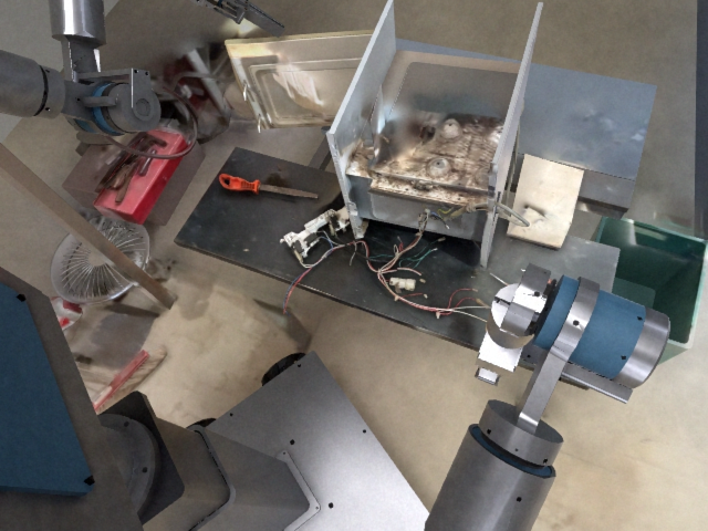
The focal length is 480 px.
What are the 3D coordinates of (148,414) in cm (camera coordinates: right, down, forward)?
(-25.4, 18.4, 59.0)

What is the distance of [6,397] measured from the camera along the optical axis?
319 millimetres

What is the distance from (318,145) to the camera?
2192 mm

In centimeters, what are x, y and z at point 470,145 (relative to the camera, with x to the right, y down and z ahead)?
(19.7, -20.3, 80.4)

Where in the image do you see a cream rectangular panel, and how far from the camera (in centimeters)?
[542,181], 99.2 centimeters

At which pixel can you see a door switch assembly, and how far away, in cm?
(299, 245), 97.8 cm

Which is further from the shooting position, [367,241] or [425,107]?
[367,241]

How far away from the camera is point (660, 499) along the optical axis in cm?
138.4

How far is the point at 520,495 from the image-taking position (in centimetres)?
34.4

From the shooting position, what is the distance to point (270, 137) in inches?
88.64

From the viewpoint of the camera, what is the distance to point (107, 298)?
74.06 inches

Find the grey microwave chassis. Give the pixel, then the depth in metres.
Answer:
(470, 120), 0.831 metres

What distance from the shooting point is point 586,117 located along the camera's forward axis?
3.531 ft

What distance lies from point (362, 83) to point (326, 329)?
1.106 m

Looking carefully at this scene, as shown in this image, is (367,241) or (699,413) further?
(699,413)

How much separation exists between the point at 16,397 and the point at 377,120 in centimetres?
61.6

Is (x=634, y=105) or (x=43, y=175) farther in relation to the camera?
(x=43, y=175)

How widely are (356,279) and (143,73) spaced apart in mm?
512

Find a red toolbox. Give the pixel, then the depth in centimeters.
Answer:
[125,191], 187.7 centimeters

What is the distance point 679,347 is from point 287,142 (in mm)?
1716

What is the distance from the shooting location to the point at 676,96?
207.1 centimetres
